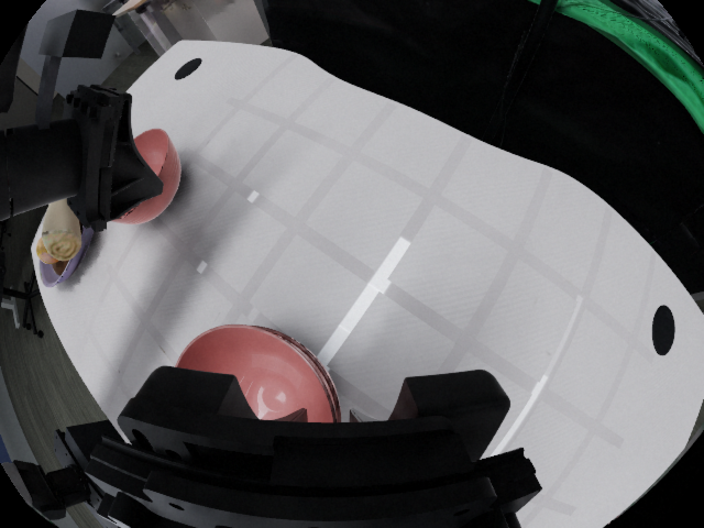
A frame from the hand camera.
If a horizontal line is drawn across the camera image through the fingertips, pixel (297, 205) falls above it.
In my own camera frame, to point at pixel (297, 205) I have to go up.
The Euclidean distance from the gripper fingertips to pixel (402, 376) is 3.2 inches.
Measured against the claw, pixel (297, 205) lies left.
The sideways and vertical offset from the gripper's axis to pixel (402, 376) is 2.2 inches right and 0.9 inches down.
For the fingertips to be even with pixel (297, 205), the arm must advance 6.0 inches.
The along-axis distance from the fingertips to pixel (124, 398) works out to 2.6 inches.
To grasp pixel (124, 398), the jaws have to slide left.
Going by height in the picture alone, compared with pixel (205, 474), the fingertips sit higher.
